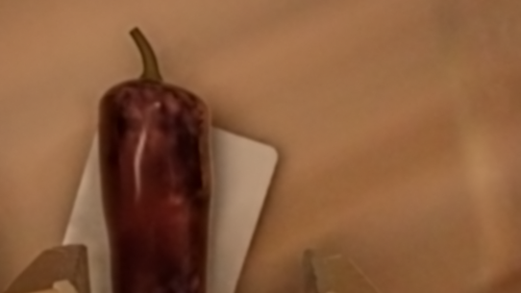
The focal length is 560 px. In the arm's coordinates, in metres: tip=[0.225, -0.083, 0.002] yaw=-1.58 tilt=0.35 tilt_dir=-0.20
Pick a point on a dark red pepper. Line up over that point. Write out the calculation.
Dark red pepper: pixel (146, 132)
Where the gripper would land: (184, 263)
Error right in the image ≈ -0.014 m
Error up in the image ≈ 0.046 m
Image right, in the arm's axes = (cos(yaw), sin(yaw)) = (cos(-1.58), sin(-1.58)) = (-0.009, -1.000)
Image up, in the arm's axes = (-sin(yaw), cos(yaw)) = (1.000, -0.009)
Move = error right × image right + error up × image up = -0.014 × (-0.009, -1.000) + 0.046 × (1.000, -0.009) = (0.046, 0.014) m
New position = tip + move = (0.225, -0.083) + (0.046, 0.014) = (0.271, -0.069) m
Distance to move = √(0.046² + 0.014²) = 0.048 m
Already lined up (within 0.02 m)? 0.048 ≥ 0.02, so no
